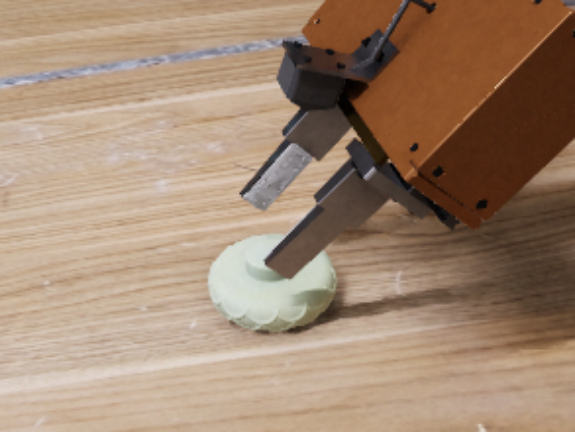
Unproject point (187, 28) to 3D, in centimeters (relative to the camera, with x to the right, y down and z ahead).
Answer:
(-9.4, -17.6, 73.4)

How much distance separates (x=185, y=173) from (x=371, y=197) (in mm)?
199

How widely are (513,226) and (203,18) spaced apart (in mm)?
405

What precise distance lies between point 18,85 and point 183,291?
31.8cm

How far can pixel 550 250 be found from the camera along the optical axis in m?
0.446

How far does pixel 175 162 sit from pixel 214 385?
206 mm

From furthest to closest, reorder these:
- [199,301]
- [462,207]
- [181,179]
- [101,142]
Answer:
[101,142], [181,179], [199,301], [462,207]

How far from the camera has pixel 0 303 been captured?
0.424 metres

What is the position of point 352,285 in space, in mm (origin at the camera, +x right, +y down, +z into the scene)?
(33, 36, 427)

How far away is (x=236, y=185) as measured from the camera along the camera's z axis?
51.1cm

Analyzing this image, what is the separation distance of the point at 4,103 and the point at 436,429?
43.9 cm

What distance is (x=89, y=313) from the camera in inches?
16.37

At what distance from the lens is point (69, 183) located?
52.1cm

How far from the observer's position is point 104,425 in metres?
0.355

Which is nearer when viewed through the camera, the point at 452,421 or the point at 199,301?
the point at 452,421

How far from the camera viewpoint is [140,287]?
0.431m

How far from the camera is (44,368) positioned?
0.384 metres

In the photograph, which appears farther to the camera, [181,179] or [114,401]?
[181,179]

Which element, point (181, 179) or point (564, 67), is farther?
point (181, 179)

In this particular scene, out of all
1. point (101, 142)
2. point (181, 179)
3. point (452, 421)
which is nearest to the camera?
point (452, 421)

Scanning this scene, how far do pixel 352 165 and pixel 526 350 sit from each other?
5.00 inches

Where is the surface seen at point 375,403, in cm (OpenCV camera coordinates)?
(3.8, 8.3, 36.2)

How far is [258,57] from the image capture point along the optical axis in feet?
2.204
